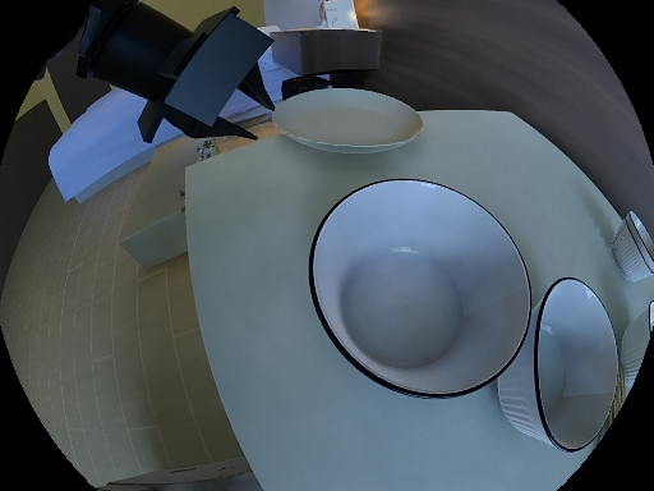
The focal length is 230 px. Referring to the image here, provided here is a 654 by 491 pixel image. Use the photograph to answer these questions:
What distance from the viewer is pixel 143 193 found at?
0.685m

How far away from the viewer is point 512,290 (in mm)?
96

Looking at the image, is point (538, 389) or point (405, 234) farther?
point (405, 234)

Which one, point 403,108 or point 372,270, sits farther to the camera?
point 403,108

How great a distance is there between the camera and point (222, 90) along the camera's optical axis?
0.066 m

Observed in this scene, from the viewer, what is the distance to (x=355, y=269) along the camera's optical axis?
0.505 feet

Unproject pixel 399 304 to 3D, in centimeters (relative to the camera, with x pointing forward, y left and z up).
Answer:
(14.2, -4.7, -3.8)

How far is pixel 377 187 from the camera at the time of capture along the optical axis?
0.126 m

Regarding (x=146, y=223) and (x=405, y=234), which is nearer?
(x=405, y=234)

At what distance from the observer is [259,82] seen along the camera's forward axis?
143 millimetres

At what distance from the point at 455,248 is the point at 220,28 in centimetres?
17.4

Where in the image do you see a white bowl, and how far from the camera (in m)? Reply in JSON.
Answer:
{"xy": [411, 326], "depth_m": 0.133}

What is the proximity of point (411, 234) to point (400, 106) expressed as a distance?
24.2cm

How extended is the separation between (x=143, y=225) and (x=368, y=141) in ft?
2.404

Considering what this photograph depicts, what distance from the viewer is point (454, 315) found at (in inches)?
5.34

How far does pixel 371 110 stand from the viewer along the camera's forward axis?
1.011 ft

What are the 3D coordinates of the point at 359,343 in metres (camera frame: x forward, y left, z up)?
(0.127, -0.019, -0.057)

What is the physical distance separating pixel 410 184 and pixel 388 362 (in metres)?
0.106
